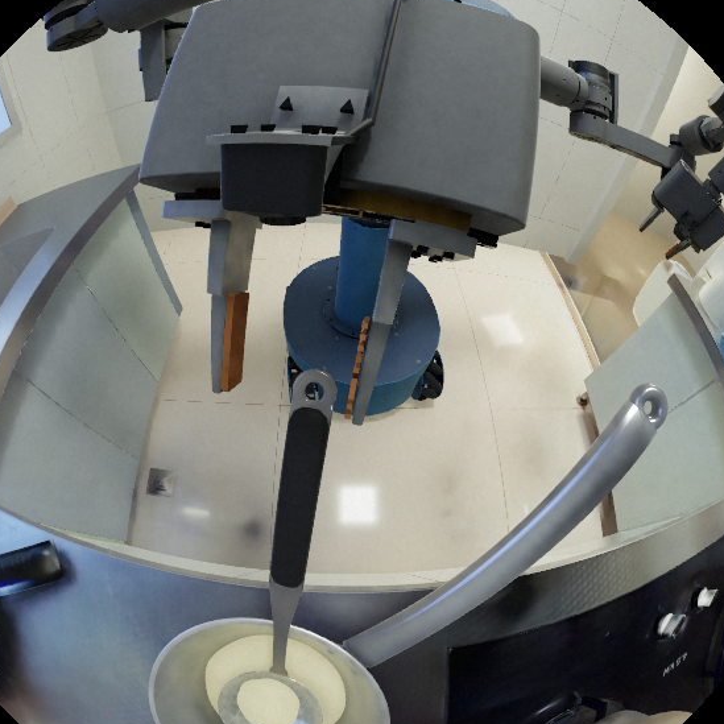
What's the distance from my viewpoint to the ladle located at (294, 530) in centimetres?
Roughly 15.0 cm.

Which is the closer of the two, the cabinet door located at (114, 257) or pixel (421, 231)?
Pixel (421, 231).

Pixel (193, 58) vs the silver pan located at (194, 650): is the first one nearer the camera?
Yes.

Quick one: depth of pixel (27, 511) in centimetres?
Roughly 37.0 cm.

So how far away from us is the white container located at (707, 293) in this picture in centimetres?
Roughly 55.5 cm.

